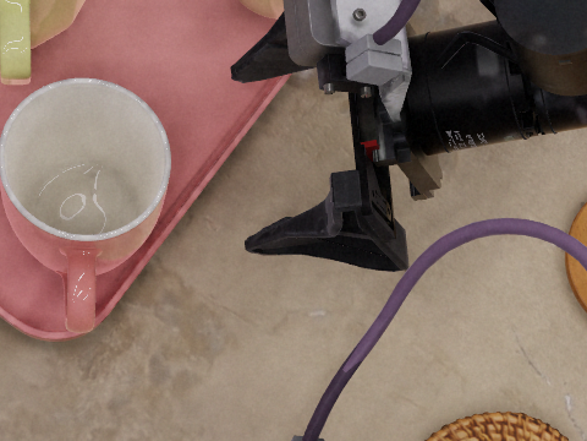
Question: what is distance of the pink cup at column 56, row 186 to the camera
I need it in cm.
Answer: 110.5 centimeters

Question: Compute the depth of the point at column 517, row 347 in camera coordinates. I need it in cm.
Answer: 112.2 centimeters

Question: depth of the point at column 368, row 287
I need it in cm.
Answer: 112.2 centimeters

Question: Is the point at column 114, row 34 more than 74 centimeters from where the picture was taken? True or false?
Answer: true

